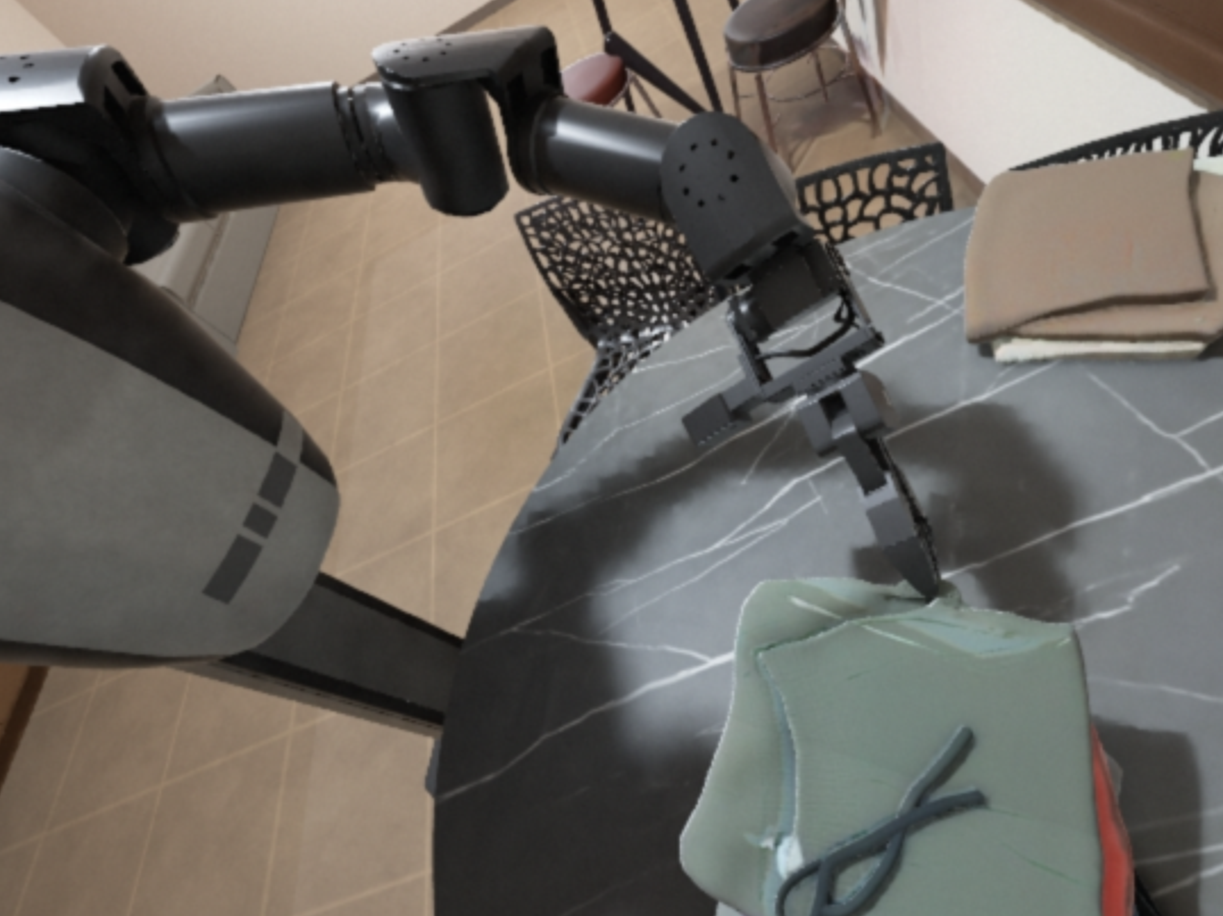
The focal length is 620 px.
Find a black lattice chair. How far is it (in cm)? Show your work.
Location: (855, 185)
Opposite edges: (814, 211), (947, 172)
Size in pixels = √((947 - 814)² + (211 - 172)²) = 139 px
Physical size ≈ 21.0 cm
Distance from the camera = focal length × physical size / size in pixels = 620 × 21.0 / 139 = 93.7 cm
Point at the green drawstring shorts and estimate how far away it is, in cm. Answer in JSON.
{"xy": [935, 821], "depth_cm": 41.8}
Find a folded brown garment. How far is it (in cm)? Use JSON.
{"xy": [1051, 262], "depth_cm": 71.4}
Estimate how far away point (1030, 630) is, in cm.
42.8
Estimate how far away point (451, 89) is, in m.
0.478
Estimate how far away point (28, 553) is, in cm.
38.6
